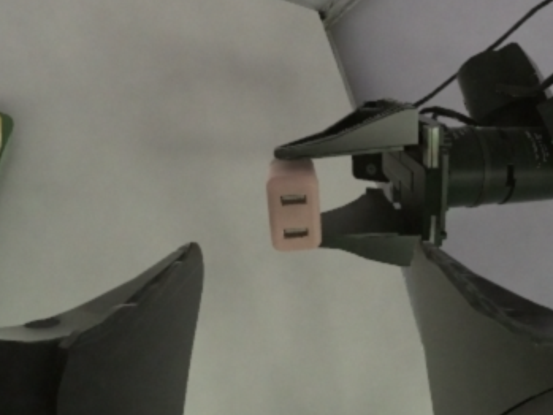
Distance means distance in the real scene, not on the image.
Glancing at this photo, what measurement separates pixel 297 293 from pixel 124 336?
1.226 feet

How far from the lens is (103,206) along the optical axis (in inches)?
13.85

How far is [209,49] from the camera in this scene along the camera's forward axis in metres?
0.490

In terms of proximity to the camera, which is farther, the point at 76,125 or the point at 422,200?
the point at 76,125

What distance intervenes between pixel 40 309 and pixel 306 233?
0.778ft

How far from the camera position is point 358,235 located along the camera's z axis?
0.745 feet

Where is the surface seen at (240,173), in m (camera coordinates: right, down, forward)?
(-0.041, -0.038, 0.455)

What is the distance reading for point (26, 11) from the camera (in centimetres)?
35.3

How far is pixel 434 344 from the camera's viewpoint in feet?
0.361

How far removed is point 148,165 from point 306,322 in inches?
9.43

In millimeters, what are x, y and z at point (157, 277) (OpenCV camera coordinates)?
(-33, 19, 107)

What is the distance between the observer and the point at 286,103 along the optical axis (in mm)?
538

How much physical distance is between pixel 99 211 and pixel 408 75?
51.4cm

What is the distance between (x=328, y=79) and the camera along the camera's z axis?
0.615m

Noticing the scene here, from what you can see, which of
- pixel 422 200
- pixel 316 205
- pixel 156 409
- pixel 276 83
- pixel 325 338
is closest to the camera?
pixel 156 409

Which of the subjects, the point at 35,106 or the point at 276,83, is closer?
the point at 35,106

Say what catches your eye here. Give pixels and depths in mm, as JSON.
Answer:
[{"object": "pink plug block", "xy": [286, 200], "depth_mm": 207}]

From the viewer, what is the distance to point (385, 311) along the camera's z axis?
0.517m
